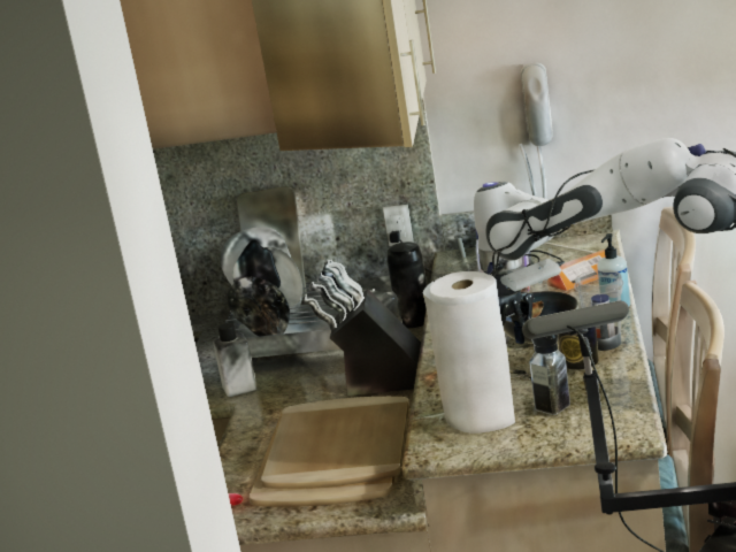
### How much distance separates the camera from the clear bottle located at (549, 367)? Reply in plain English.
It's roughly 2.59 m from the lens.

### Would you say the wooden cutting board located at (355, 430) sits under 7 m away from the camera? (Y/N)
Y.

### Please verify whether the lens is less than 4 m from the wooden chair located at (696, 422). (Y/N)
Y.

